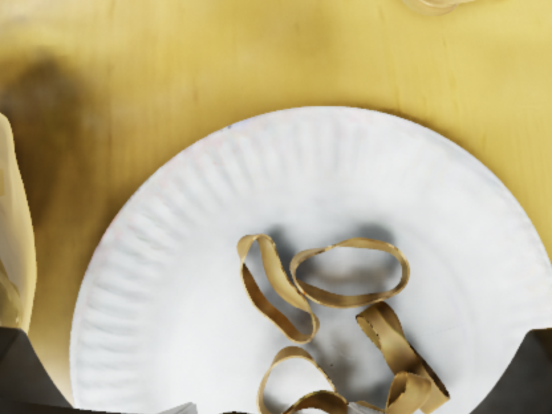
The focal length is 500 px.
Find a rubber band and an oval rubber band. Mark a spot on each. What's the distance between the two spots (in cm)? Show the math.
Rubber band: pixel (336, 404), depth ≈ 15.1 cm
Oval rubber band: pixel (321, 293), depth ≈ 20.7 cm
Difference in the image plane ≈ 2.7 cm
Depth difference = 20.7 − 15.1 = 5.6 cm
Straight-line distance = √(difference in the image plane² + depth difference²) = √(2.7² + 5.6²) = 6.2 cm
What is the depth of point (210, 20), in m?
0.233
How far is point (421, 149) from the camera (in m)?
0.214
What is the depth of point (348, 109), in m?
0.215
